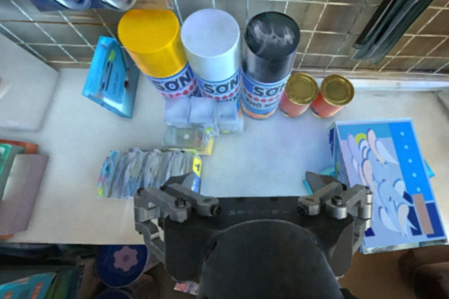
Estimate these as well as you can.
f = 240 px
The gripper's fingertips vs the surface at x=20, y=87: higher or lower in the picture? lower
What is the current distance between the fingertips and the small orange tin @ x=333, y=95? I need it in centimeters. 22.0
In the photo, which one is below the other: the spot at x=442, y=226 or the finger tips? the spot at x=442, y=226
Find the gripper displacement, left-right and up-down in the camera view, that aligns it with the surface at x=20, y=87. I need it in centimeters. left 35.1, up 8.8
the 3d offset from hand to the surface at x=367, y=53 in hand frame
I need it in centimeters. right 17.5, up 13.4, forward 11.6
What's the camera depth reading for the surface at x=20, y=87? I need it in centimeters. 37.0
